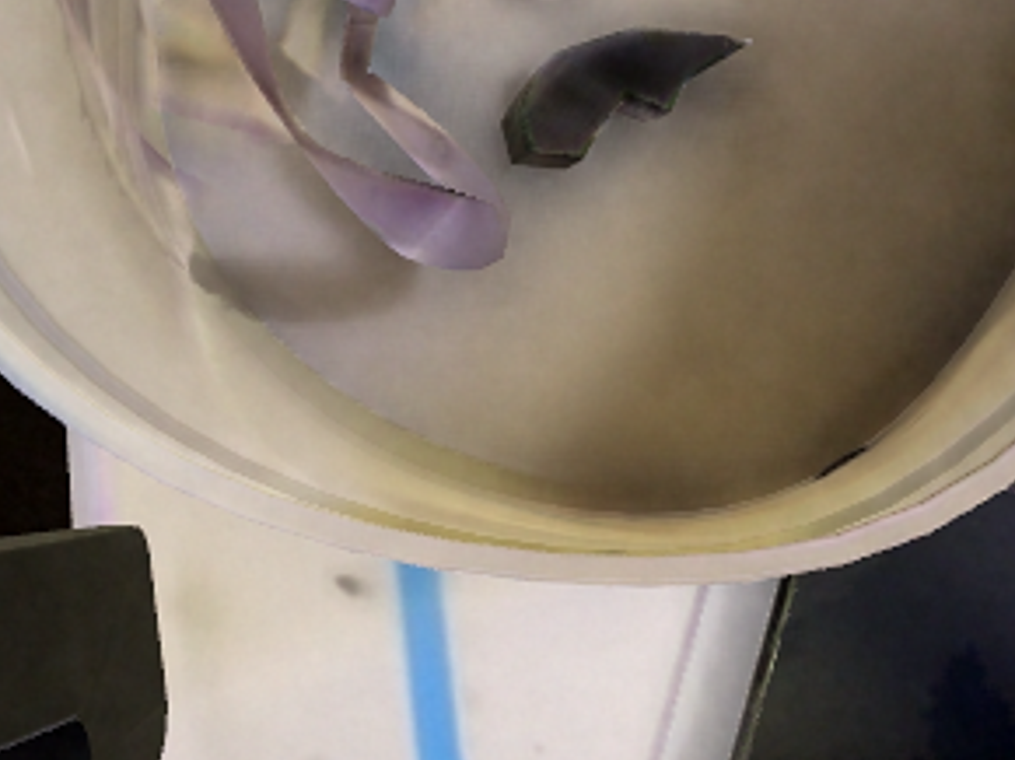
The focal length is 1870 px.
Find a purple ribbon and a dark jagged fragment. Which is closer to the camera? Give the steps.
Purple ribbon: at (456, 239), depth ≈ 22.4 cm
Dark jagged fragment: at (537, 117), depth ≈ 24.6 cm
Compare the depths: 22.4 < 24.6
Closer to the camera: purple ribbon
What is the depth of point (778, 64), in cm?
25.5
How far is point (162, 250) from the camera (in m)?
0.232
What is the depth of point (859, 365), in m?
0.250
